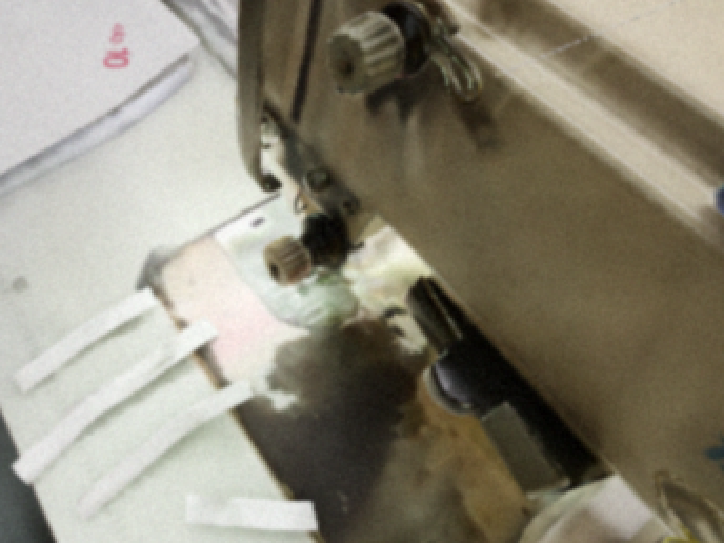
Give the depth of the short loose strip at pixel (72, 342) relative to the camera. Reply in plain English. About 250 millimetres from the camera.
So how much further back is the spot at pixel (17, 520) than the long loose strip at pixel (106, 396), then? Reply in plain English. I'd say 312 millimetres.
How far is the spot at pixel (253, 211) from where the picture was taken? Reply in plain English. Estimated at 333 millimetres.
